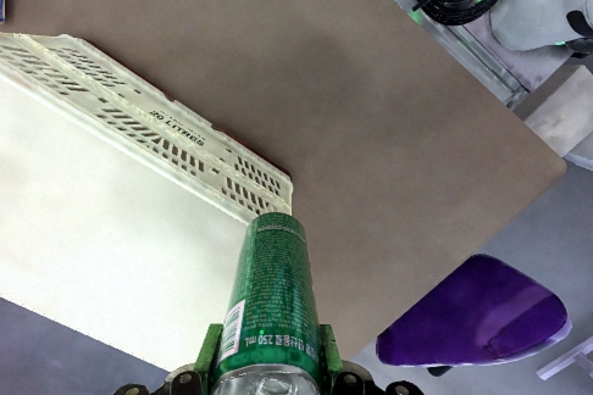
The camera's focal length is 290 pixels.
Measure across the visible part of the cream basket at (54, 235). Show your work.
Real size ≈ 32.3 cm
Edges: (19, 304), (126, 63)
Size in the image = √((126 − 19)² + (304 − 63)²) = 264 px
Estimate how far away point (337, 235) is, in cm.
54.8
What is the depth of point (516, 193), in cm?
51.6
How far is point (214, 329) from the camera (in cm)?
15.5
